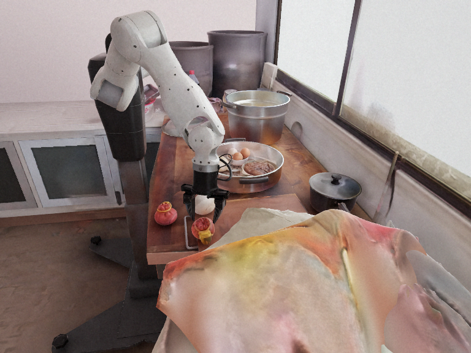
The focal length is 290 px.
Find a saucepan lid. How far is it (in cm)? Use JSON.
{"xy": [343, 182], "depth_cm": 106.9}
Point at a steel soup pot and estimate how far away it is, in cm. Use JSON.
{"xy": [248, 122], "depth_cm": 152.8}
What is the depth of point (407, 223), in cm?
87.0
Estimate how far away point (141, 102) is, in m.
1.17
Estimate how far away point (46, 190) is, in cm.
211.6
